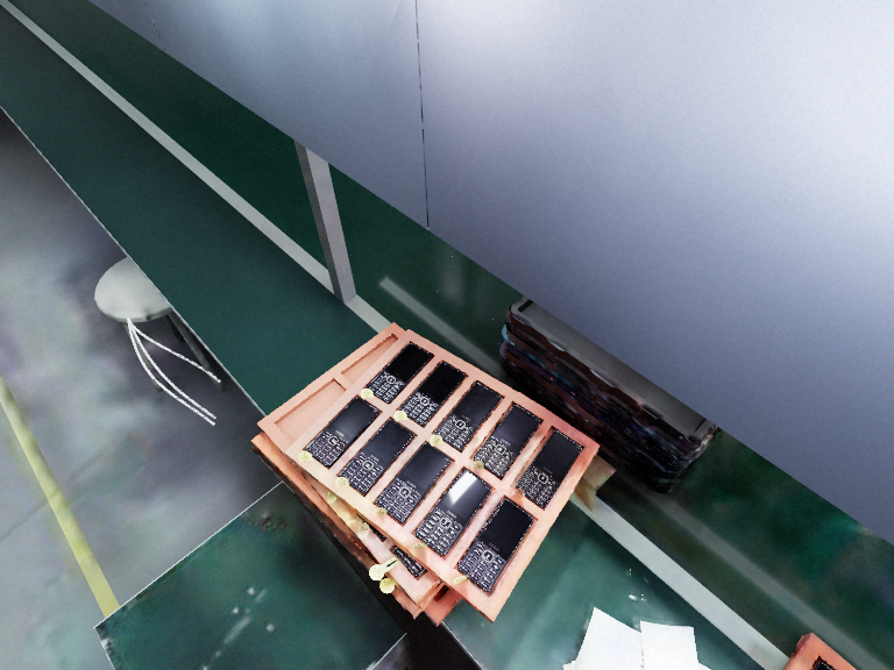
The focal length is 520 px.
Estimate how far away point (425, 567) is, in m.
0.747
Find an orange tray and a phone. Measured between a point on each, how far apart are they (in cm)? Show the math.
Orange tray: pixel (435, 562), depth ≈ 74.1 cm
Phone: pixel (441, 383), depth ≈ 92.9 cm
Offset across the image ≈ 23.7 cm
Depth offset = 92.9 − 74.1 = 18.8 cm
Total distance = √(offset across the image² + depth offset²) = √(23.7² + 18.8²) = 30.3 cm
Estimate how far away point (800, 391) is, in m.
0.323
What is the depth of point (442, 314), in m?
1.205
